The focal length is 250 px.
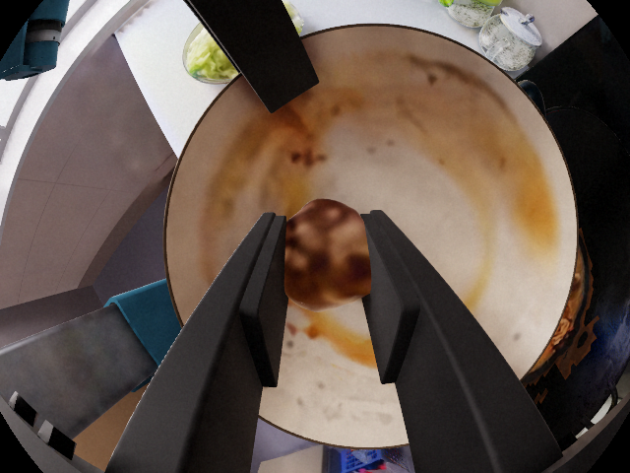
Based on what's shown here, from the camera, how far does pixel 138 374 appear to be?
24.4 centimetres

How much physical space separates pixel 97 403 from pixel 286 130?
345 mm

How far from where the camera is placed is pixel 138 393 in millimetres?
1037

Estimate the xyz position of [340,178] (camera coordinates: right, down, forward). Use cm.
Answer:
(1.2, -2.7, 11.2)

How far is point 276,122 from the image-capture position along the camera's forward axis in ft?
0.329

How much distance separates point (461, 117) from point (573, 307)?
0.341 metres

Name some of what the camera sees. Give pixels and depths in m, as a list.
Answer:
- glass jar [500,49]: 0.215 m
- clear round dish [189,41]: 0.271 m
- blue plastic basket [346,453]: 1.132 m

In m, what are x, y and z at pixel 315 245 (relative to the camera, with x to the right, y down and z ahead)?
(0.000, 0.002, 0.064)

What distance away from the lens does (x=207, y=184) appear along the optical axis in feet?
0.307

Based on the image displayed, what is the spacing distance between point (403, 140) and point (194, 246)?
106 millimetres

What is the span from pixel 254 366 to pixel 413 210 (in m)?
0.098

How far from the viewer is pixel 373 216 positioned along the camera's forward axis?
0.067m

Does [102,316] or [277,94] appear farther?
[102,316]

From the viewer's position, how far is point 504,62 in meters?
0.243

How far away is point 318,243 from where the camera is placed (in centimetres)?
6.4

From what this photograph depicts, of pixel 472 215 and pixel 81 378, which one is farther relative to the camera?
pixel 81 378

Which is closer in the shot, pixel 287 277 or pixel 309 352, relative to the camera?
pixel 287 277

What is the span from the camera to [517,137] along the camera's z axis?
0.086 metres
